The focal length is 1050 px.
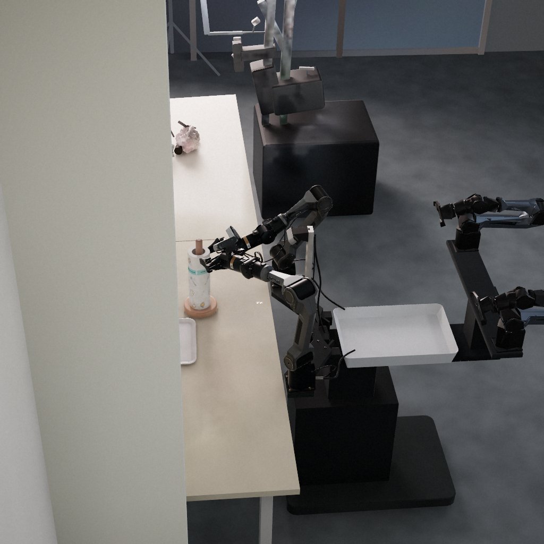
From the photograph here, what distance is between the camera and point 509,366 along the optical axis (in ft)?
16.350

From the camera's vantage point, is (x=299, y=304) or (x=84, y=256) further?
(x=299, y=304)

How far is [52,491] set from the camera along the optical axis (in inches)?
99.61

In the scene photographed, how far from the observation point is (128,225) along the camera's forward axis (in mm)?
2090

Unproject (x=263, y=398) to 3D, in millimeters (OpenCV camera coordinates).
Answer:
(-31, 443, 3698)

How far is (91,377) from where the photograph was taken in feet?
7.622

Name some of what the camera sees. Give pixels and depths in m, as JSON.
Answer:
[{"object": "wooden paper towel holder", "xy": [214, 304], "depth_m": 4.078}]

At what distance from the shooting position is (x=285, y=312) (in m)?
5.270

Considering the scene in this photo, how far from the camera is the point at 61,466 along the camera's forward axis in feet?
8.139

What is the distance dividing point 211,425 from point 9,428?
1647 millimetres

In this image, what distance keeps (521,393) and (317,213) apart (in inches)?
58.90

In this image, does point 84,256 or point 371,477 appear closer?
point 84,256

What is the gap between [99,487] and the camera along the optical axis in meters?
2.536

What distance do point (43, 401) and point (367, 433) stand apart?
2.011m

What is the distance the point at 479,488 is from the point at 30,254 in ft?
9.159

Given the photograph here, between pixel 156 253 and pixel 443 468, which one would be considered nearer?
pixel 156 253

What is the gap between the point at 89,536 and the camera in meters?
2.640

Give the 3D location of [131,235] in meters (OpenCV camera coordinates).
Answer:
(-0.281, -0.074, 2.105)
